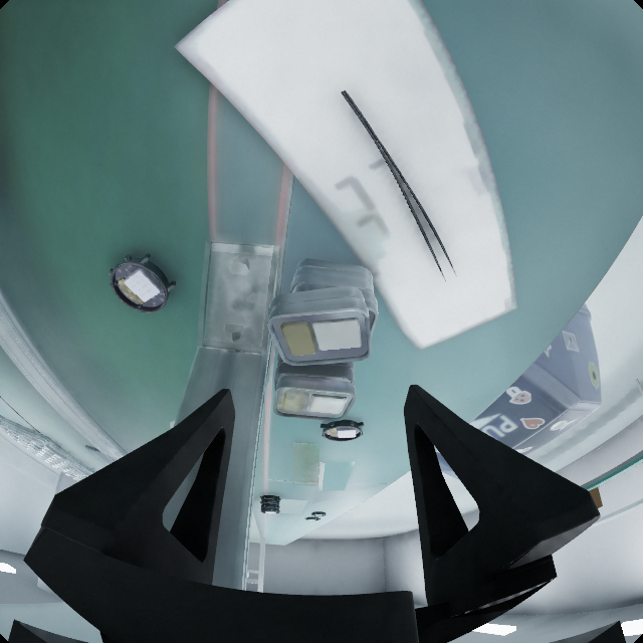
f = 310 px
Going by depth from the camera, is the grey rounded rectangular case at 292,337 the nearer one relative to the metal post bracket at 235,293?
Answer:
Yes
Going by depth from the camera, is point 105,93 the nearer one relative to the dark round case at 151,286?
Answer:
Yes
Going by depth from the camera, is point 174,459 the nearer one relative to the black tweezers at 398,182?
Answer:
Yes
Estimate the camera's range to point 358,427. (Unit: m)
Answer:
0.311 meters from the camera.
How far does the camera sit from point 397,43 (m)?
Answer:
Close to 0.086 meters.
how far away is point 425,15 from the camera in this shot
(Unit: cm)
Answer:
7.6 centimeters, roughly.
